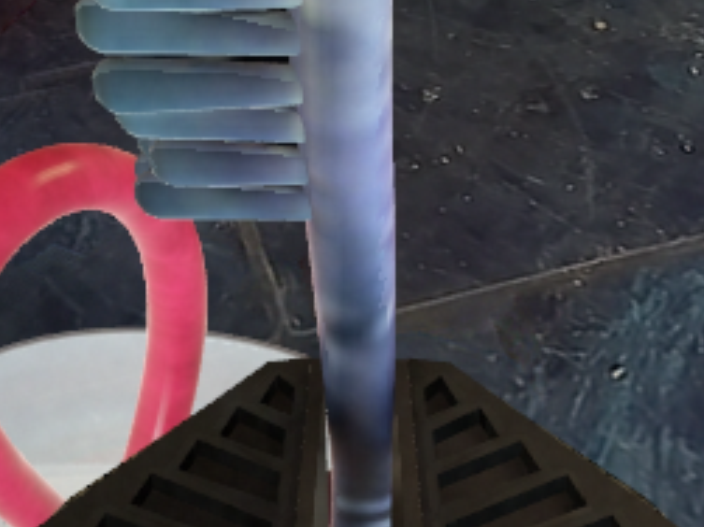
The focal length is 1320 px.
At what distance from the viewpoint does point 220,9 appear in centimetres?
6.7

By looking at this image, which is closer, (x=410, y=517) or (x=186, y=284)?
(x=410, y=517)

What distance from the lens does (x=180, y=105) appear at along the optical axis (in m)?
0.071

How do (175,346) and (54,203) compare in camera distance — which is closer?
(54,203)

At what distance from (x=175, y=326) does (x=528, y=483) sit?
0.123 meters

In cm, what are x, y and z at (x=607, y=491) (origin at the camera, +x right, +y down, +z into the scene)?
(1.7, 1.5, 8.5)

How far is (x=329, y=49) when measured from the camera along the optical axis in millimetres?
67

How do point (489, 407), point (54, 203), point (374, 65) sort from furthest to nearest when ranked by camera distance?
1. point (54, 203)
2. point (489, 407)
3. point (374, 65)

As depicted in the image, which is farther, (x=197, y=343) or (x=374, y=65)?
(x=197, y=343)

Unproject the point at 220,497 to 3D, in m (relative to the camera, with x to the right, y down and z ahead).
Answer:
(-0.008, 0.015, 0.085)

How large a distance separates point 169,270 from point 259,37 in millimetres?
128

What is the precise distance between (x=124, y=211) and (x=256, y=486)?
9.2 cm

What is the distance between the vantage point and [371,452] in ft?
0.340

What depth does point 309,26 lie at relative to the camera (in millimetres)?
67

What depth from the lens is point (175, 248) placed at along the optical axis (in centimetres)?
18.9

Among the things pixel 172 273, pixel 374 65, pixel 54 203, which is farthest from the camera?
pixel 172 273

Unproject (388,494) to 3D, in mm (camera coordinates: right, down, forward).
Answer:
(3, 19, 110)

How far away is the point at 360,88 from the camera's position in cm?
7.0

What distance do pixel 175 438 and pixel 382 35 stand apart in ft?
0.117

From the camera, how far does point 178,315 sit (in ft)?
0.660

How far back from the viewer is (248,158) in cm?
7.6
